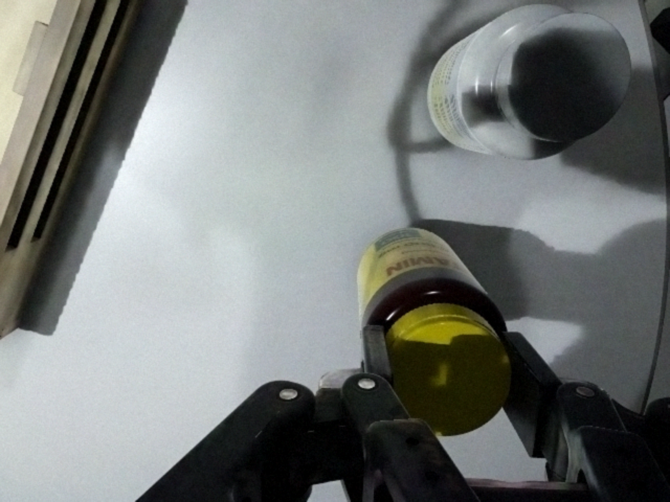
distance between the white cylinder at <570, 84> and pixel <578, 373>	20.2 centimeters.
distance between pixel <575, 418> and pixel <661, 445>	2.2 centimeters.
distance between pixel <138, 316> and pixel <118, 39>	14.9 centimeters.
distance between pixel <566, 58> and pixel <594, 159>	12.9 centimeters.
